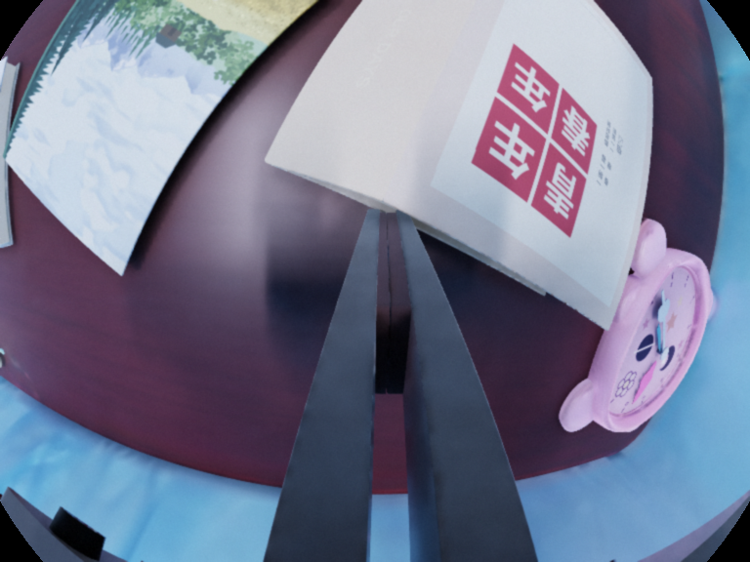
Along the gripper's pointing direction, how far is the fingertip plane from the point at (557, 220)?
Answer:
0.2 in
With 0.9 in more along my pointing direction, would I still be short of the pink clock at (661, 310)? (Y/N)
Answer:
Y
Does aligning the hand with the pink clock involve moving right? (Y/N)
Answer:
Y
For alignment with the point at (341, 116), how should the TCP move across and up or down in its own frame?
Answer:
0.6 in left, then 1.6 in up
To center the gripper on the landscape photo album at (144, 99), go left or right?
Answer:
left
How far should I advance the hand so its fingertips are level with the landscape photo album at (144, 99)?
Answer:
1.0 in
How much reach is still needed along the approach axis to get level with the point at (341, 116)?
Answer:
0.3 in
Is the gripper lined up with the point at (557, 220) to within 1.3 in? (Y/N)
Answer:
N
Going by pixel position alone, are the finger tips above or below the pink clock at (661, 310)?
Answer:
above
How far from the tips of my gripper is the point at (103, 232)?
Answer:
5.7 in
